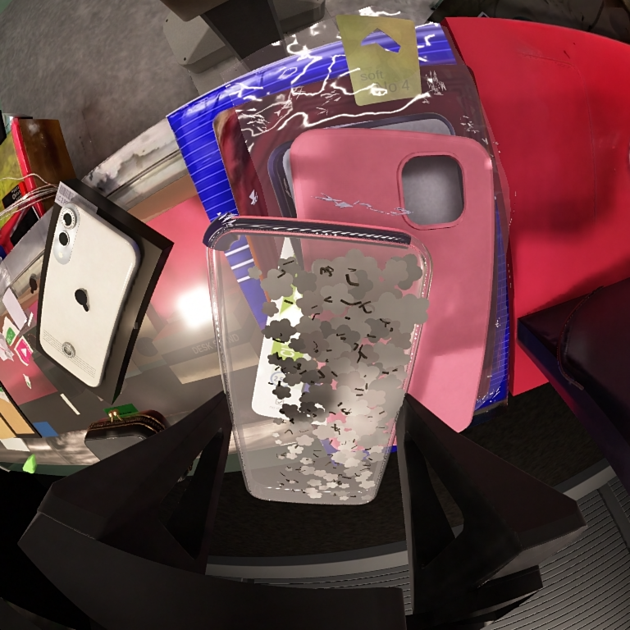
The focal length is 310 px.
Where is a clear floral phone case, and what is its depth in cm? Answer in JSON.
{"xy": [353, 328], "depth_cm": 9.1}
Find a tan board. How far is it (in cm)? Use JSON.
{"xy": [20, 422], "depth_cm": 30.1}
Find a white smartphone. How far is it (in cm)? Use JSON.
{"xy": [93, 248], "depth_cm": 15.9}
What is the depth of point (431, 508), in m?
0.082
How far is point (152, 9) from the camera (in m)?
0.739
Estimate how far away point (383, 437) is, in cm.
11.4
